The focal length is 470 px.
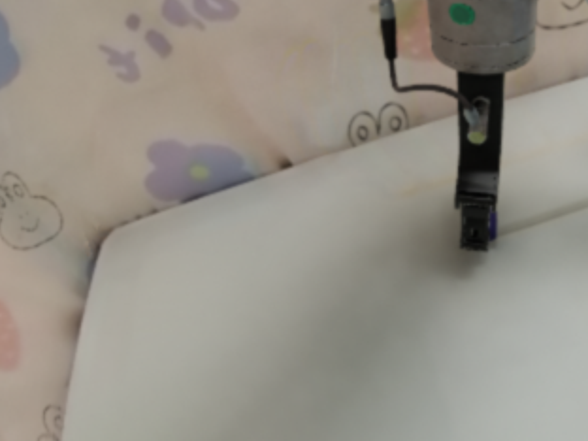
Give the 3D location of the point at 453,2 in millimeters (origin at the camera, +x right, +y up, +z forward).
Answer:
(70, 99, 188)

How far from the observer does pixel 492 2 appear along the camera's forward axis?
0.179 metres

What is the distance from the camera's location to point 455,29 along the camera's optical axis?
7.82 inches

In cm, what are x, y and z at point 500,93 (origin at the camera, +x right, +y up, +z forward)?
(10.6, 6.6, 22.1)

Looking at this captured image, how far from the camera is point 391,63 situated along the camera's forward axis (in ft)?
0.812

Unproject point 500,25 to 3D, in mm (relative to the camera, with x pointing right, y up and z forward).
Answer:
(93, 89, 187)

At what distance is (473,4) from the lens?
0.183 metres

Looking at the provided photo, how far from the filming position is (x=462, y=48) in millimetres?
204

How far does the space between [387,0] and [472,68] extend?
0.058 m

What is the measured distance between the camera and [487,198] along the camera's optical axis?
0.843 feet

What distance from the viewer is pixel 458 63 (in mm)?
212

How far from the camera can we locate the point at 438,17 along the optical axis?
0.204 meters

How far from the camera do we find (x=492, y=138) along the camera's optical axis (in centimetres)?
24.6

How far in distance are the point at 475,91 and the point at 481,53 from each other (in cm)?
2.9
